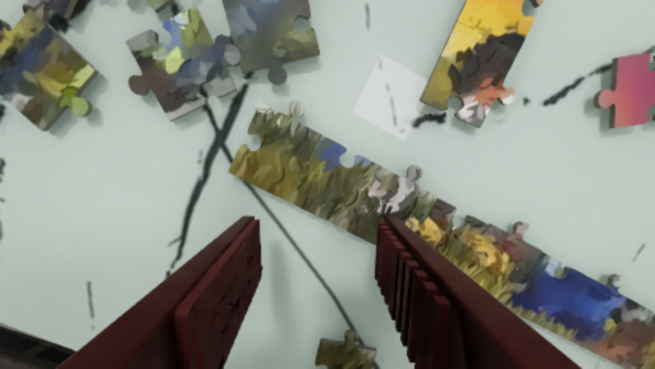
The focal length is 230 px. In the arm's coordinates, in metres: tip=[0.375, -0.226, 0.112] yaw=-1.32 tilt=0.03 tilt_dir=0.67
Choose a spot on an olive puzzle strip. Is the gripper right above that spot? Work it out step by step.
Olive puzzle strip: at (294, 142)
Spot straight below the gripper: (320, 225)
Error right in the picture ≈ -0.010 m
Error up in the picture ≈ 0.036 m
Picture right, in the arm's axes = (cos(yaw), sin(yaw)) = (cos(-1.32), sin(-1.32)) = (0.248, -0.969)
Picture up, in the arm's axes = (-sin(yaw), cos(yaw)) = (0.969, 0.248)
Move = error right × picture right + error up × picture up = -0.010 × (0.248, -0.969) + 0.036 × (0.969, 0.248) = (0.032, 0.019) m
Target = tip + move = (0.375, -0.226) + (0.032, 0.019) = (0.407, -0.207) m
Length of the move = √(0.032² + 0.019²) = 0.037 m
Lined up (within 0.02 m)? 0.037 ≥ 0.02, so no
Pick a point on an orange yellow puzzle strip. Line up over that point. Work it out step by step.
Orange yellow puzzle strip: at (453, 72)
Spot straight below the gripper: (320, 225)
Error right in the picture ≈ 0.053 m
Error up in the picture ≈ 0.064 m
Picture right, in the arm's axes = (cos(yaw), sin(yaw)) = (cos(-1.32), sin(-1.32)) = (0.248, -0.969)
Picture up, in the arm's axes = (-sin(yaw), cos(yaw)) = (0.969, 0.248)
Move = error right × picture right + error up × picture up = 0.053 × (0.248, -0.969) + 0.064 × (0.969, 0.248) = (0.075, -0.035) m
Target = tip + move = (0.375, -0.226) + (0.075, -0.035) = (0.450, -0.261) m
Length of the move = √(0.075² + (-0.035)²) = 0.083 m
Already lined up (within 0.02 m)? 0.083 ≥ 0.02, so no
